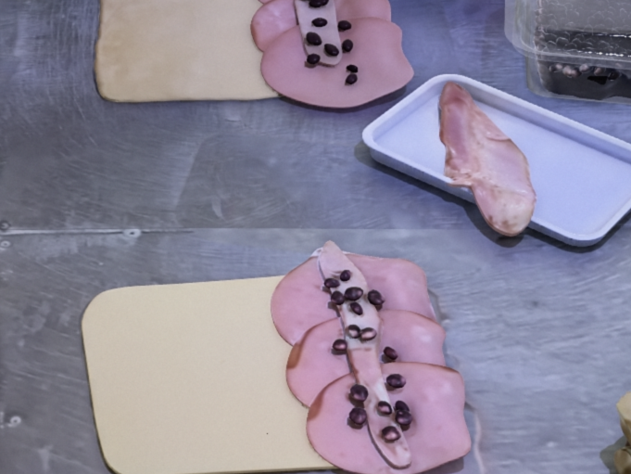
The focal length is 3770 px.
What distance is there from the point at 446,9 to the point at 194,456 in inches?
24.69

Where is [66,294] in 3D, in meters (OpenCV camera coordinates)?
(-0.185, 0.043, 2.800)

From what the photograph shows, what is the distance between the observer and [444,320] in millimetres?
2794

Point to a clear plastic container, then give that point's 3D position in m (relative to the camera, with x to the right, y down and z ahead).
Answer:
[559, 4], at (0.196, -0.187, 3.026)

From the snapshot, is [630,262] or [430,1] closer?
[630,262]

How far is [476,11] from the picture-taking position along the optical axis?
3.135 meters

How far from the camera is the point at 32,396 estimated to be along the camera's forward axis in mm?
2702

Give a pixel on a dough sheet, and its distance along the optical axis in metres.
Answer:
(148, 344), 2.749 metres

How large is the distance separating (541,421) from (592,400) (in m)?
0.046

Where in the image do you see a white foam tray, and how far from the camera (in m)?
(578,178), 2.940 m

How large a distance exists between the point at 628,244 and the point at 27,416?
50.1 centimetres

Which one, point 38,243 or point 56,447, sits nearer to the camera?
point 56,447

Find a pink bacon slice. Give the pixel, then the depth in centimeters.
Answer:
(498, 175), 293.0 centimeters

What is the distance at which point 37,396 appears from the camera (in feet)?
8.865

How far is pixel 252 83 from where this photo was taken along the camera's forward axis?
119.25 inches

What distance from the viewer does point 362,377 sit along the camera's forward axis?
106.94 inches

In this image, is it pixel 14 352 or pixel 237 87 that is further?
pixel 237 87

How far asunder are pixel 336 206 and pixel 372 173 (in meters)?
0.053

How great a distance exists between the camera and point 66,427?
8.778 feet

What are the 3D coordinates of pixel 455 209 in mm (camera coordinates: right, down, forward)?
(108, -21, 2908)

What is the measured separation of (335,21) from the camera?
10.137 feet
